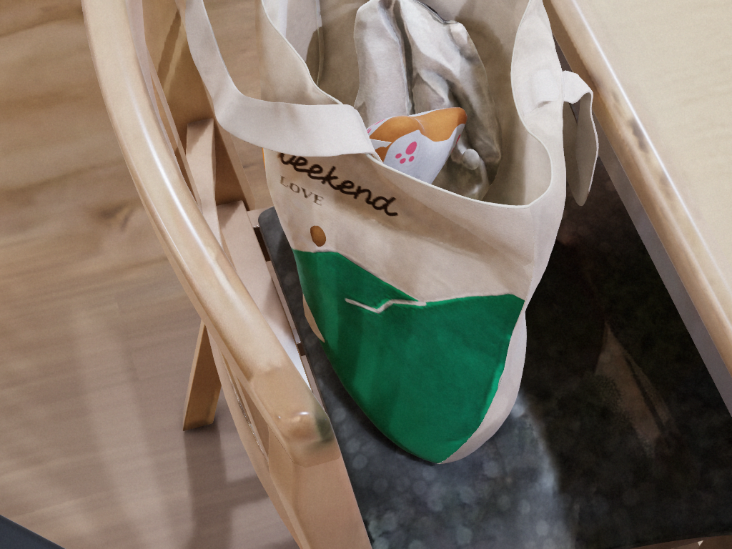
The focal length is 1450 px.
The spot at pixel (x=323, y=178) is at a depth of 993 millimeters.
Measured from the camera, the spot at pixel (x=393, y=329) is 1069 millimeters away.
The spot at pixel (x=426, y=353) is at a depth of 1056 millimeters.
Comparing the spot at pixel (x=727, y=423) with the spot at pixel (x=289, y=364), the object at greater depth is the spot at pixel (x=727, y=423).
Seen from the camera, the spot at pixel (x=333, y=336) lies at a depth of 1152 millimeters.
